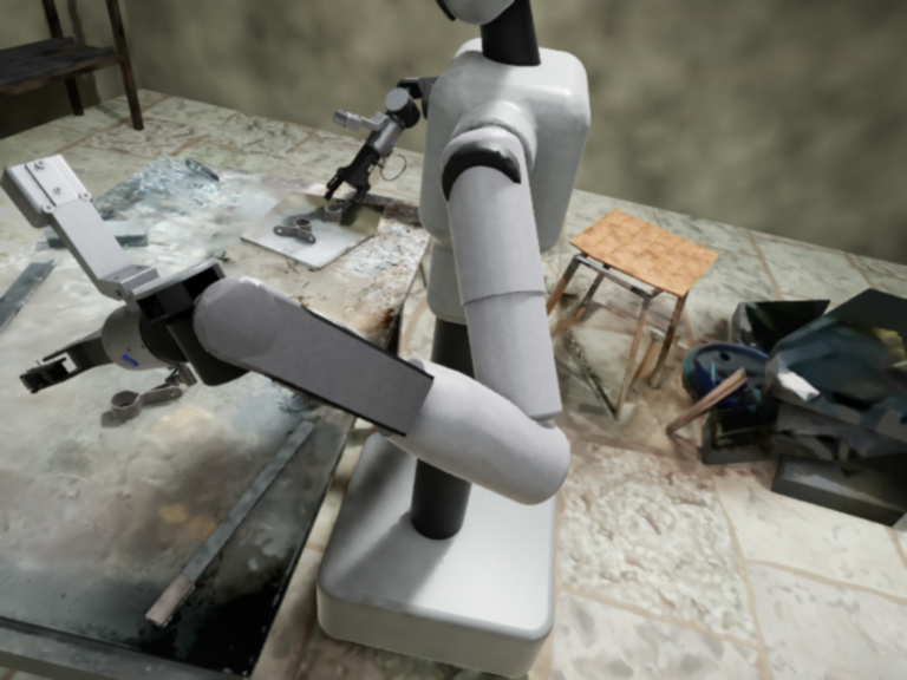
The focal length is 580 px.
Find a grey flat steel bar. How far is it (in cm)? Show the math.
Pixel: (210, 547)
Endpoints: (153, 624), (313, 423)
Size in pixels = sqrt((313 - 153)^2 + (624 - 423)^2) = 257 px
Actual size ≈ 31.5 cm
Depth = focal length * actual size / size in pixels = 580 * 31.5 / 257 = 71.1 cm
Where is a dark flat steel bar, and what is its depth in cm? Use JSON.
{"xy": [34, 267], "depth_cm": 106.4}
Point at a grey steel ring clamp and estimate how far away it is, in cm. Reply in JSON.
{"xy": [115, 404], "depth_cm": 83.6}
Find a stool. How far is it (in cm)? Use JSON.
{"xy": [665, 272], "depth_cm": 197.1}
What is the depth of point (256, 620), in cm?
64.0
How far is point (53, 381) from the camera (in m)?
0.53
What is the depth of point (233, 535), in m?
0.71
